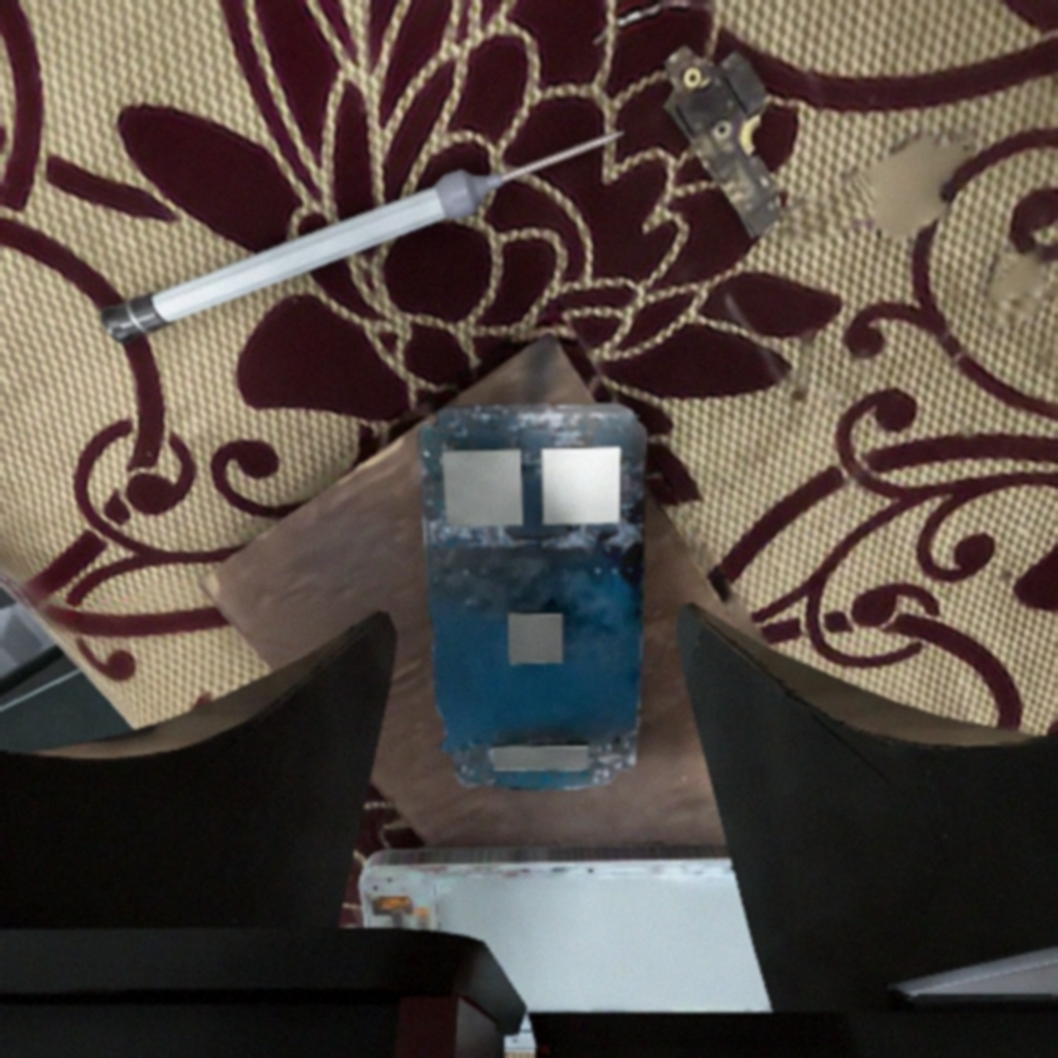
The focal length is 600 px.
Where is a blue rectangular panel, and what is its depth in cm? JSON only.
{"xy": [521, 616], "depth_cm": 16.3}
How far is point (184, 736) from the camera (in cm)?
7.6
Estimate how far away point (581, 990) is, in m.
0.199
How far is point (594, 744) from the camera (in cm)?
17.6
